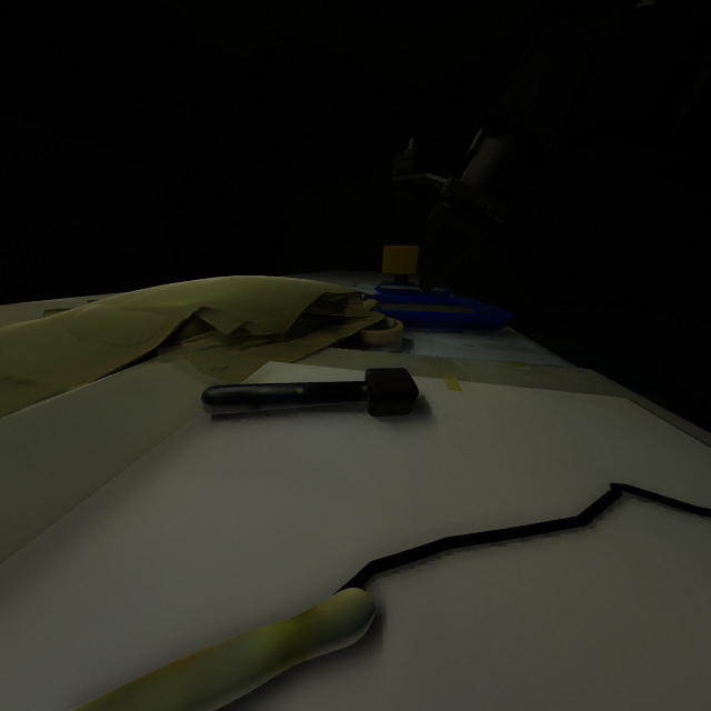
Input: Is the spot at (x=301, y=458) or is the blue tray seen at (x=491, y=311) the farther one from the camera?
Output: The blue tray seen at (x=491, y=311)
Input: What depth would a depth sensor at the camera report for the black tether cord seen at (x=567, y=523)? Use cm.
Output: 7.2 cm
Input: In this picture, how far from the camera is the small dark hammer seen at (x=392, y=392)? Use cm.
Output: 11.5 cm
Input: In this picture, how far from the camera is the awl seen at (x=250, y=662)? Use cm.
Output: 4.3 cm
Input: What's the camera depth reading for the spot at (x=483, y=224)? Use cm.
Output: 20.9 cm
